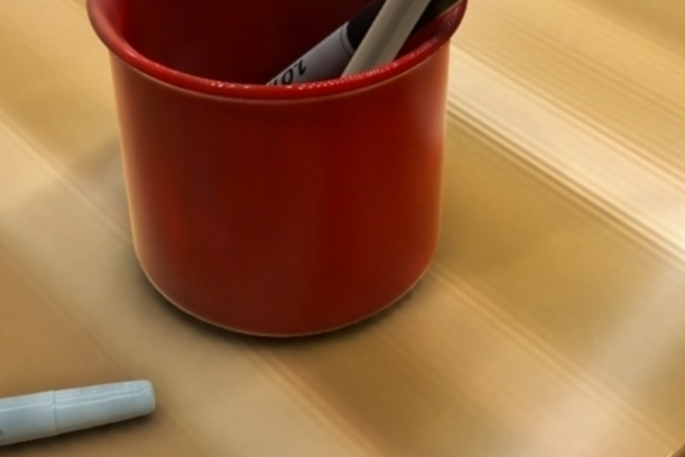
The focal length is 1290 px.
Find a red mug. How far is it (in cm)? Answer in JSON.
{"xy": [352, 175], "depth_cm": 29.0}
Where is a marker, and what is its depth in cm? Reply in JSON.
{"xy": [65, 410], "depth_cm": 28.9}
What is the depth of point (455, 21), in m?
0.29
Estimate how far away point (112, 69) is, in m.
0.30
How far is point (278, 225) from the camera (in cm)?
29.3
